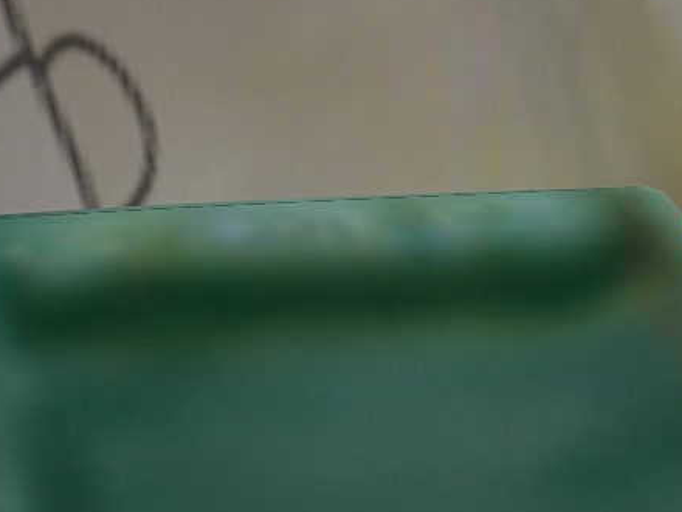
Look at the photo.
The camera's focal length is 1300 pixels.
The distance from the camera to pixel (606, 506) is 9 cm.
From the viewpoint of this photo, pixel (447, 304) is 8 cm away.
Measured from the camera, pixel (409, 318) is 8 cm away.
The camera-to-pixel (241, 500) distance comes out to 8 cm.
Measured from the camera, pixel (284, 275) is 8 cm away.
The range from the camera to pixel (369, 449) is 8 cm.
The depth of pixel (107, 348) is 8 cm.
